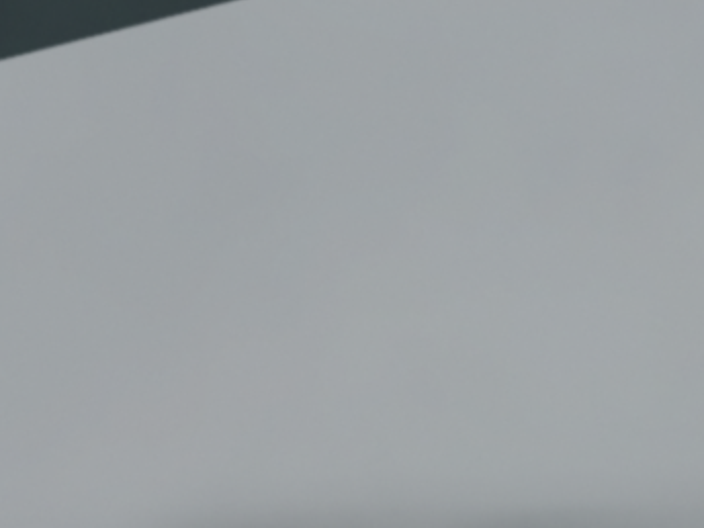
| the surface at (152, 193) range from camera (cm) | 24.3 |
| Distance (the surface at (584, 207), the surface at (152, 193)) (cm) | 8.7 |
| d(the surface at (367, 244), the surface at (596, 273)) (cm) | 4.3 |
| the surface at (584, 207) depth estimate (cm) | 22.4 |
